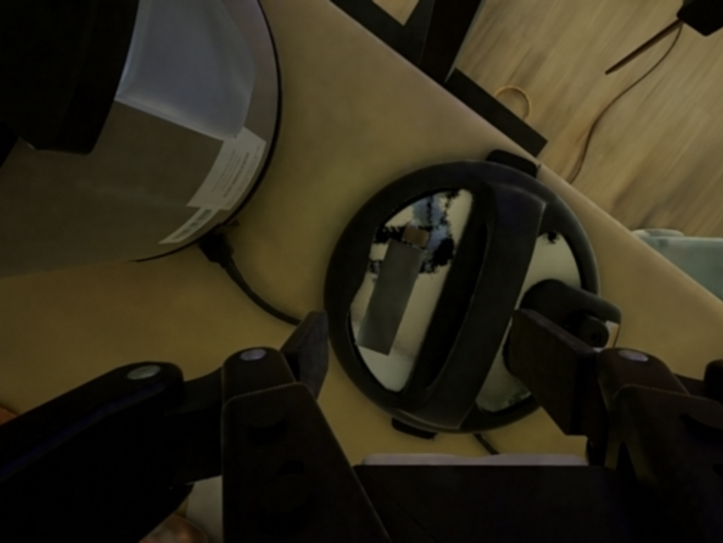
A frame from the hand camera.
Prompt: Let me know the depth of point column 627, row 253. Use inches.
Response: The depth is 11.6 in.

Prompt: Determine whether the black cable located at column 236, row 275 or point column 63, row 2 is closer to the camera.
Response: Point column 63, row 2 is closer.

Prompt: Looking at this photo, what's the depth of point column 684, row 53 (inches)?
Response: 35.1 in from the camera.

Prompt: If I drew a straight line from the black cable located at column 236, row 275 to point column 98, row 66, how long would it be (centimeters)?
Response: 21.4 cm

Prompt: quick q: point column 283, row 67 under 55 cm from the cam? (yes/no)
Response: Yes.

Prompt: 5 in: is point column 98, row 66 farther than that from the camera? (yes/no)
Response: No.

